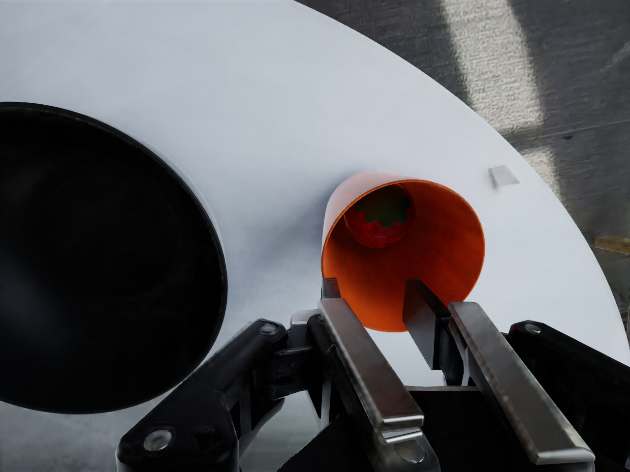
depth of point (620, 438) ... 10.3cm
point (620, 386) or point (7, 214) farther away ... point (7, 214)
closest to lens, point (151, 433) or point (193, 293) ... point (151, 433)
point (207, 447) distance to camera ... 7.8cm
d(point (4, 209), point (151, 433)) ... 22.4cm
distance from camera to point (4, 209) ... 22.6cm
